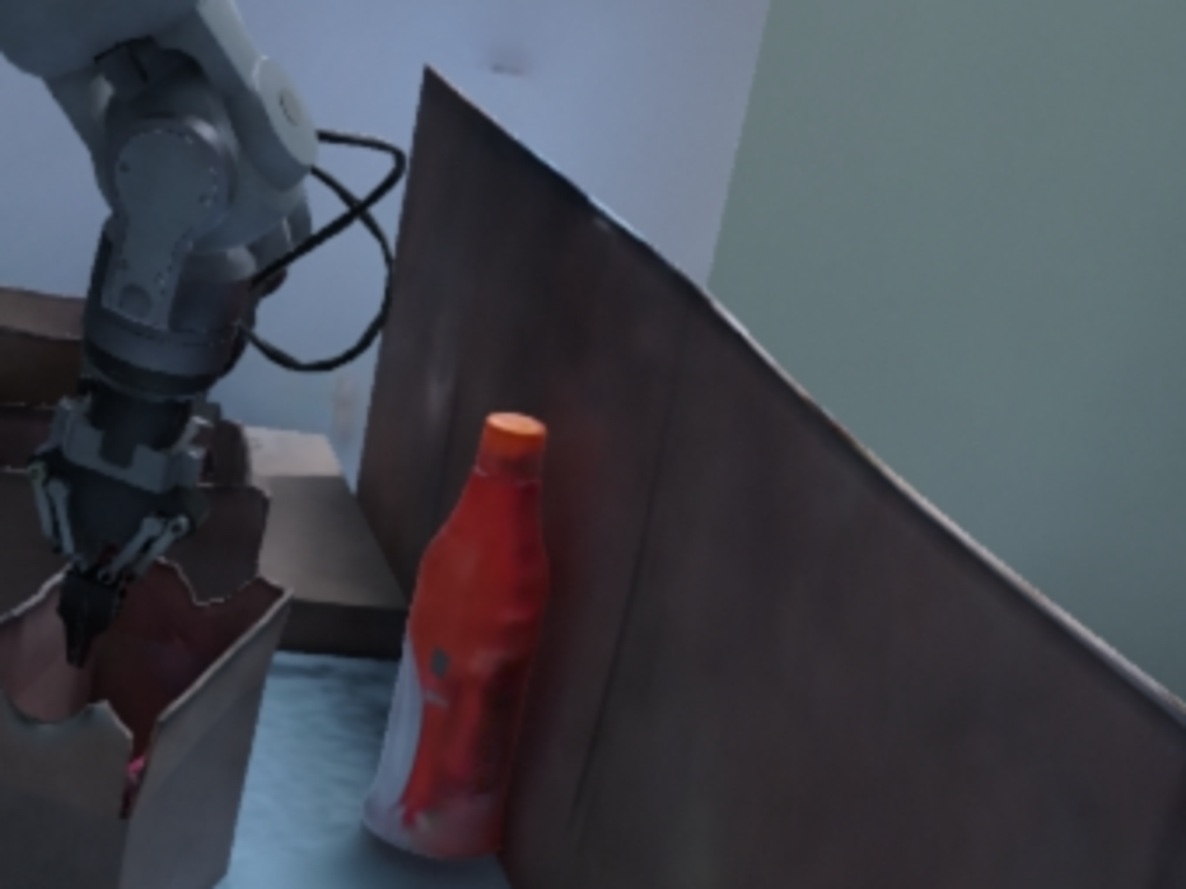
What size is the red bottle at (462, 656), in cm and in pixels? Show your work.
Actual size ≈ 25.2 cm
Edges: (425, 853), (496, 480)
Size in the image = sqrt((496 - 425)^2 + (853 - 480)^2) = 380 px
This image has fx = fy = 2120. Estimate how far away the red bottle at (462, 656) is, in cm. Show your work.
Distance = focal length * actual size / size in the image = 2120 * 25.2 / 380 = 140.6 cm
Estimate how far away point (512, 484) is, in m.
1.323
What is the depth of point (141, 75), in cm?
95.7
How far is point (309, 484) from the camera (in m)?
1.943
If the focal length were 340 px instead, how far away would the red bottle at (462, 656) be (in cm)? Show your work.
Distance = focal length * actual size / size in the image = 340 * 25.2 / 380 = 22.5 cm
